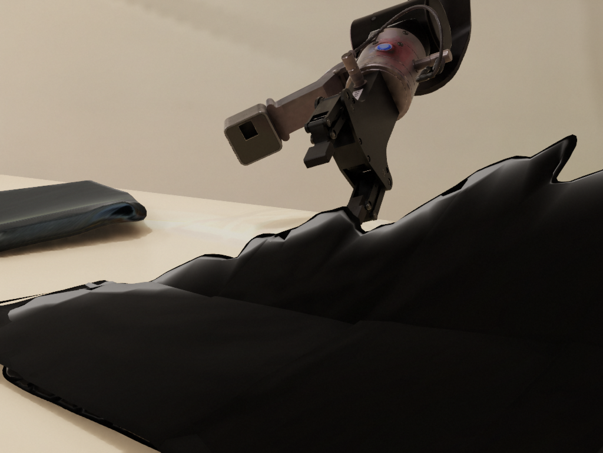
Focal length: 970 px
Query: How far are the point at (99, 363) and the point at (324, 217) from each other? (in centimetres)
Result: approx. 19.2 centimetres
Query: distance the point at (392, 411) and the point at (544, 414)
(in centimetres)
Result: approx. 7.1 centimetres
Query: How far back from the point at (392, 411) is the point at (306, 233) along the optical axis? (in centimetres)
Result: approx. 22.4 centimetres
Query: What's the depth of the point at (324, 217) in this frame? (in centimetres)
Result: approx. 67.7 centimetres
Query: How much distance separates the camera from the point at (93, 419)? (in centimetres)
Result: approx. 52.7 centimetres
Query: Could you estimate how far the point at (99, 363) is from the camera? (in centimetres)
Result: approx. 57.0 centimetres
